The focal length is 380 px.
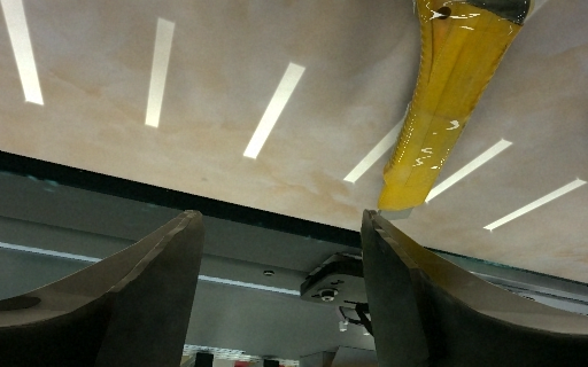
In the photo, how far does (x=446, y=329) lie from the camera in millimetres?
76

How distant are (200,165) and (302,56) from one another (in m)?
0.087

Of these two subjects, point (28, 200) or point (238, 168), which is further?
point (28, 200)

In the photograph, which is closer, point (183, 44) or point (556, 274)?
point (183, 44)

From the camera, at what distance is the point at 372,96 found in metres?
0.153

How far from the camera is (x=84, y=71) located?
148 millimetres

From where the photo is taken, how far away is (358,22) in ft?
0.412

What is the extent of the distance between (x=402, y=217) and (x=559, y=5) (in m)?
0.124

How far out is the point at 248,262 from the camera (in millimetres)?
306

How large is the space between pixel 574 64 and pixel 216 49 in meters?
0.127

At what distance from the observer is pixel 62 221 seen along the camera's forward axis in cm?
25.8

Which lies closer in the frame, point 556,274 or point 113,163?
point 113,163

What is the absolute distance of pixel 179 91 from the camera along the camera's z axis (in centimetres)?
15.5

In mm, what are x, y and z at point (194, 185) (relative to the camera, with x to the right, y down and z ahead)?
(-56, 1, 215)

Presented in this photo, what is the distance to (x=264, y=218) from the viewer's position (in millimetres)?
257

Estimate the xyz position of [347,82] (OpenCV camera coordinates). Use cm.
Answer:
(2.0, -3.9, 14.7)

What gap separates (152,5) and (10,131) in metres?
0.110
